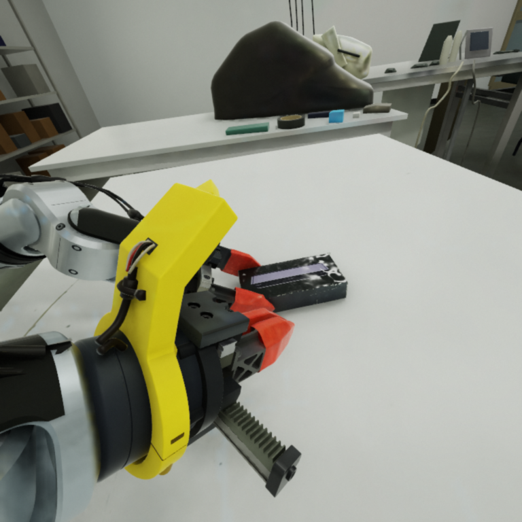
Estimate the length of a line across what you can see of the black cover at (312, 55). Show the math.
Actual span ~ 61.3 cm
Edge pixels: (222, 63), (372, 50)
Span in the image = sqrt((372 - 222)**2 + (63 - 50)**2) = 151 px
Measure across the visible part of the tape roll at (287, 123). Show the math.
Actual span ~ 8.9 cm
Edge pixels: (277, 122), (305, 122)
Span in the image = 305 - 277 = 28 px
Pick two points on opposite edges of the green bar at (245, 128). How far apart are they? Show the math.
Actual span ~ 14.2 cm
Edge pixels: (225, 131), (269, 126)
Span in the image = sqrt((269 - 225)**2 + (131 - 126)**2) = 44 px
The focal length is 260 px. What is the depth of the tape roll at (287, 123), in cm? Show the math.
Distance = focal length * actual span / span in the image = 260 * 8.9 / 28 = 82.6 cm
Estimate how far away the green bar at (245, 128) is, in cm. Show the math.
Distance = focal length * actual span / span in the image = 260 * 14.2 / 44 = 83.9 cm
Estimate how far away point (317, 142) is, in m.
0.87
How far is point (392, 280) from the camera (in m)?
0.30
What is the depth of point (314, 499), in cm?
16.3
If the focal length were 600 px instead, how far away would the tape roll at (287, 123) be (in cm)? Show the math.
Distance = focal length * actual span / span in the image = 600 * 8.9 / 28 = 190.7 cm
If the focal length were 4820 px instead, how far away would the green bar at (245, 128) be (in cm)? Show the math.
Distance = focal length * actual span / span in the image = 4820 * 14.2 / 44 = 1555.5 cm
